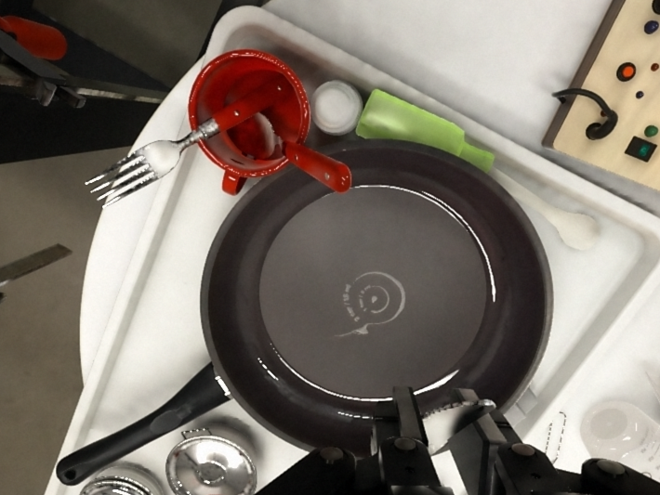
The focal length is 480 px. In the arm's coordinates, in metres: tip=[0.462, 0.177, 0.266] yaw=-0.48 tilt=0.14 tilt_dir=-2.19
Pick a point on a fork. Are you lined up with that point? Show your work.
Fork: pixel (245, 107)
Where the gripper would land: (381, 223)
Error right in the image ≈ -0.117 m
Error up in the image ≈ 0.100 m
Image right, in the arm's axes = (cos(yaw), sin(yaw)) = (cos(-0.48), sin(-0.48)) = (0.887, -0.462)
Image up, in the arm's axes = (-sin(yaw), cos(yaw)) = (0.462, 0.887)
Move = error right * image right + error up * image up = -0.117 * (0.887, -0.462) + 0.100 * (0.462, 0.887) = (-0.058, 0.143) m
Goal = tip + move = (0.462, 0.177) + (-0.058, 0.143) = (0.404, 0.320) m
Distance to move = sqrt((-0.058)^2 + 0.143^2) = 0.154 m
Lined up (within 0.02 m)? 0.154 >= 0.02, so no
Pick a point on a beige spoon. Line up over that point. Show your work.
Beige spoon: pixel (580, 236)
Where the gripper would land: (381, 223)
Error right in the image ≈ 0.186 m
Error up in the image ≈ -0.006 m
Image right, in the arm's axes = (cos(yaw), sin(yaw)) = (cos(-0.48), sin(-0.48)) = (0.887, -0.462)
Image up, in the arm's axes = (-sin(yaw), cos(yaw)) = (0.462, 0.887)
Move = error right * image right + error up * image up = 0.186 * (0.887, -0.462) + (-0.006) * (0.462, 0.887) = (0.162, -0.091) m
Goal = tip + move = (0.462, 0.177) + (0.162, -0.091) = (0.624, 0.086) m
Distance to move = sqrt(0.162^2 + (-0.091)^2) = 0.186 m
Already lined up (within 0.02 m)? 0.186 >= 0.02, so no
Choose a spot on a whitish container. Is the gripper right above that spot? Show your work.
Whitish container: pixel (338, 98)
Where the gripper would land: (381, 223)
Error right in the image ≈ -0.042 m
Error up in the image ≈ 0.108 m
Image right, in the arm's axes = (cos(yaw), sin(yaw)) = (cos(-0.48), sin(-0.48)) = (0.887, -0.462)
Image up, in the arm's axes = (-sin(yaw), cos(yaw)) = (0.462, 0.887)
Move = error right * image right + error up * image up = -0.042 * (0.887, -0.462) + 0.108 * (0.462, 0.887) = (0.013, 0.115) m
Goal = tip + move = (0.462, 0.177) + (0.013, 0.115) = (0.475, 0.292) m
Distance to move = sqrt(0.013^2 + 0.115^2) = 0.116 m
Lined up (within 0.02 m)? 0.116 >= 0.02, so no
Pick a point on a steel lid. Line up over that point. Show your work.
Steel lid: pixel (224, 462)
Where the gripper would land: (381, 223)
Error right in the image ≈ -0.153 m
Error up in the image ≈ -0.256 m
Image right, in the arm's axes = (cos(yaw), sin(yaw)) = (cos(-0.48), sin(-0.48)) = (0.887, -0.462)
Image up, in the arm's axes = (-sin(yaw), cos(yaw)) = (0.462, 0.887)
Move = error right * image right + error up * image up = -0.153 * (0.887, -0.462) + (-0.256) * (0.462, 0.887) = (-0.254, -0.156) m
Goal = tip + move = (0.462, 0.177) + (-0.254, -0.156) = (0.208, 0.021) m
Distance to move = sqrt((-0.254)^2 + (-0.156)^2) = 0.298 m
Already lined up (within 0.02 m)? 0.298 >= 0.02, so no
